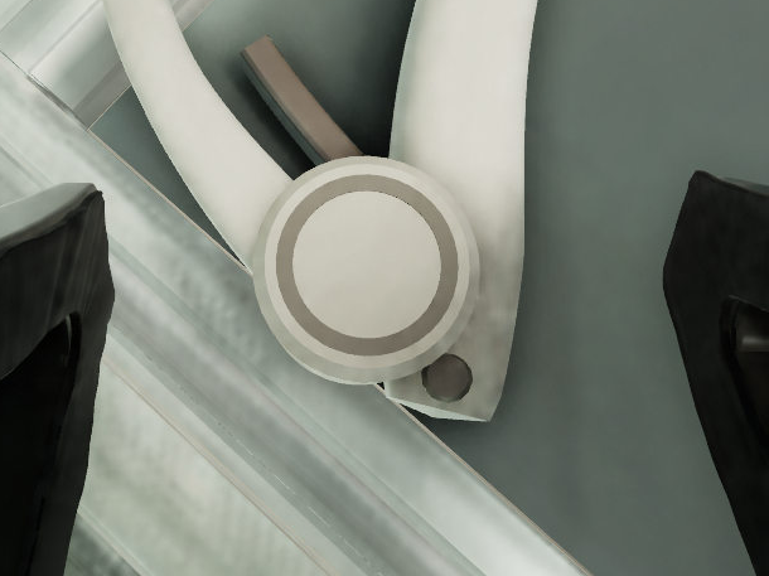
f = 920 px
Relative to the gripper's current aim, how far over and up or down is the spot at (201, 468)? A rough figure will do.
Answer:
2 cm to the left, then 5 cm down
Suppose you drive the end effector forward by 3 cm. Would you still come up short of the spot at (201, 468)? Answer yes or no.
Answer:
no
How much further along its pointing direction must the tool tip go to reach the level of the off-white v-shaped gadget at (341, 247)? A rough figure will do.
Answer:
about 1 cm
